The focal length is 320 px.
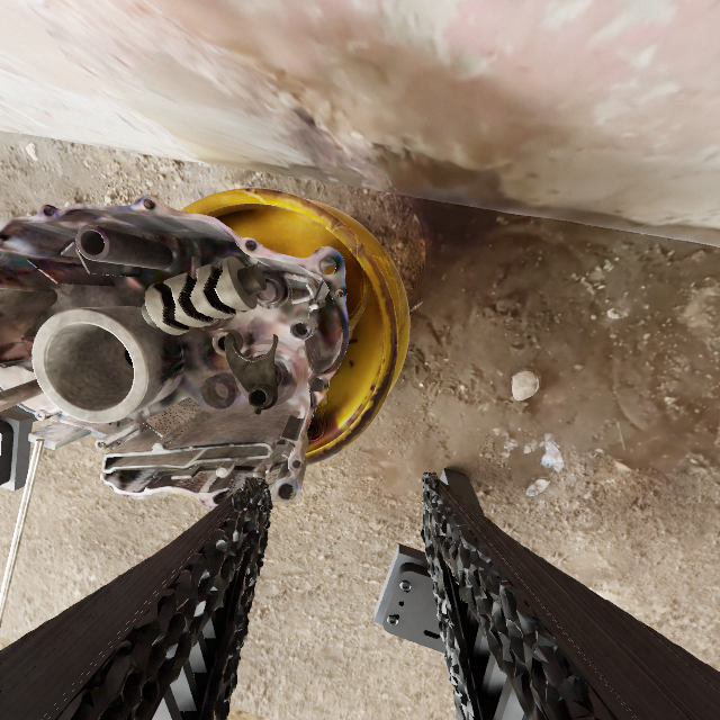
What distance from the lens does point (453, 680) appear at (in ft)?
0.220

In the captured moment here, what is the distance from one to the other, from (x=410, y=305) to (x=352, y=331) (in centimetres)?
23.5

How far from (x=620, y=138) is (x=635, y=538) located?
22.82 inches

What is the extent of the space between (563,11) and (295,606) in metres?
0.821

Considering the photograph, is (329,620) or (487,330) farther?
(329,620)

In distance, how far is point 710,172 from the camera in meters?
0.277

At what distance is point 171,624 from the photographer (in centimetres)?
4.6

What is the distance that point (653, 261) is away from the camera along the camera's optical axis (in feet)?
1.451

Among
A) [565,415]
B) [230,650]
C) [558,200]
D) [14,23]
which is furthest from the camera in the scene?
[565,415]

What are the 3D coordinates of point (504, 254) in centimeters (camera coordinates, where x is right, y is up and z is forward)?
(21.2, 15.4, 46.4)

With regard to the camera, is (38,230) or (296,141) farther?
(296,141)

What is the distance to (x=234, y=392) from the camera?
0.247m

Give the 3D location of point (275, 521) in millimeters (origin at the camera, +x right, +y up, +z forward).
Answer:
(-155, -295, 579)

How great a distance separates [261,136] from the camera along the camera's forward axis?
1.190ft

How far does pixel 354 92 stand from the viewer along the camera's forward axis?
0.262 meters

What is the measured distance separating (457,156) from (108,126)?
0.446 meters

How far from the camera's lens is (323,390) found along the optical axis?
0.639 feet
